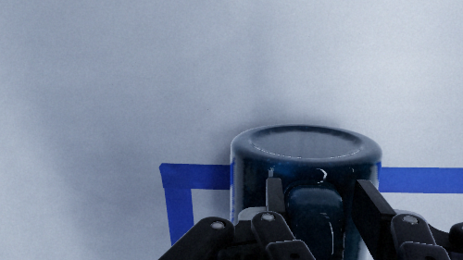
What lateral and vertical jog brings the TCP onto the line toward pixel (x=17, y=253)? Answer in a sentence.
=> Translate 267 millimetres to the left and 124 millimetres down.
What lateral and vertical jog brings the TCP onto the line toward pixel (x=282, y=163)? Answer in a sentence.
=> Translate 17 millimetres to the left and 12 millimetres up.
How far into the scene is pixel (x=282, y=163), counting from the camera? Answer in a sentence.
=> It's about 179 millimetres away.
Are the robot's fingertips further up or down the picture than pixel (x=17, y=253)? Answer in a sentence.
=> The robot's fingertips are further up in the picture.
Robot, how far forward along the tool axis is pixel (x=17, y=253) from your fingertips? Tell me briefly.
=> 112 millimetres from the fingertips.
